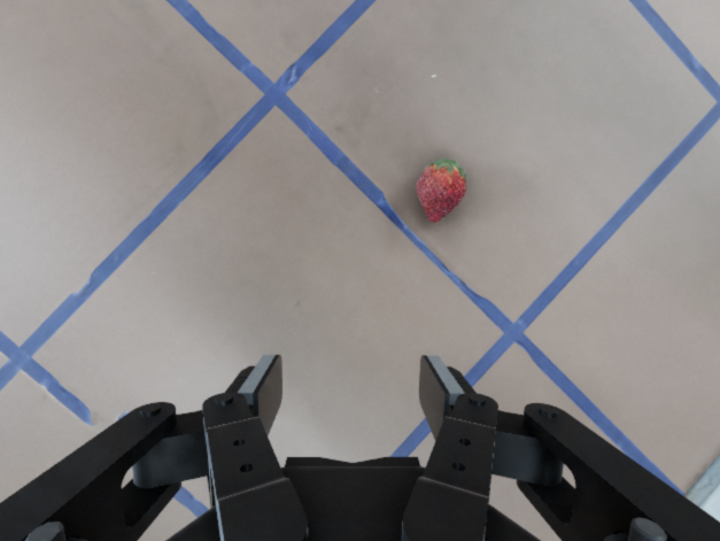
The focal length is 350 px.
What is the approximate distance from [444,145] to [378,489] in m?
0.24

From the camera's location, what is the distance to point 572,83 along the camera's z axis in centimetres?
26.6

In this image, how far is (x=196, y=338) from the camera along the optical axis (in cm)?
24.1

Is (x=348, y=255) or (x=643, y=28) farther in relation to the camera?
(x=643, y=28)

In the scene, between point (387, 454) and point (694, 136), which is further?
point (694, 136)

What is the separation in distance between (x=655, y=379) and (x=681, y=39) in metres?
0.26

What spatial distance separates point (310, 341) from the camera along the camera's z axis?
0.810ft

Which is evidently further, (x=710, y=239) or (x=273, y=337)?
(x=710, y=239)

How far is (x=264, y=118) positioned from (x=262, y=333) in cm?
14.8

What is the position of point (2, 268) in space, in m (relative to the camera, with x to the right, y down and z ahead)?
(-0.236, -0.001, 0.232)

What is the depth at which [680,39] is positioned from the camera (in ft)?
0.90

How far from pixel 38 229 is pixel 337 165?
203 millimetres

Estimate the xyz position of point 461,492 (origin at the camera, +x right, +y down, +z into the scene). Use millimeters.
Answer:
(17, 38, 59)

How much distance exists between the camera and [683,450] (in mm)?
268

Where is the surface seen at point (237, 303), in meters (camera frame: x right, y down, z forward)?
(-0.086, 0.024, 0.244)

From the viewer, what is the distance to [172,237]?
0.791 feet

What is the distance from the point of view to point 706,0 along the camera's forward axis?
275mm

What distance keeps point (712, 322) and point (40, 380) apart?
489 millimetres

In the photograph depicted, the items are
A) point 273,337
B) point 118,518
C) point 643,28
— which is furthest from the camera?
point 643,28

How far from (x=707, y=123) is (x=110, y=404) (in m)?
0.48

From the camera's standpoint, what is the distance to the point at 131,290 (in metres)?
0.24

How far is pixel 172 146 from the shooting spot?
0.24m

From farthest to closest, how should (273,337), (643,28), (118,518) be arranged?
(643,28)
(273,337)
(118,518)
